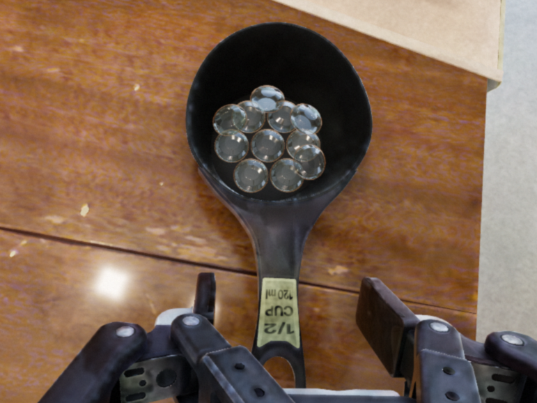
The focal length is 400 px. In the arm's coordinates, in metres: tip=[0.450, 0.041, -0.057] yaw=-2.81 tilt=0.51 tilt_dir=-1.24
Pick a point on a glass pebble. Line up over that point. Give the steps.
Glass pebble: at (233, 145)
Spot straight below the gripper: (275, 293)
Offset right in the image ≈ -0.021 m
Offset up in the image ≈ 0.073 m
Image right, in the arm's axes = (cos(yaw), sin(yaw)) = (cos(-2.81), sin(-2.81)) = (-0.946, -0.326)
Image up, in the arm's axes = (-sin(yaw), cos(yaw)) = (0.326, -0.946)
Move = offset right * image right + offset up * image up = -0.021 * (-0.946, -0.326) + 0.073 * (0.326, -0.946) = (0.044, -0.062) m
Target = tip + move = (0.450, 0.041) + (0.044, -0.062) = (0.494, -0.021) m
Distance to move = sqrt(0.044^2 + (-0.062)^2) = 0.076 m
Lined up before moving (within 0.02 m)? 0.076 >= 0.02, so no
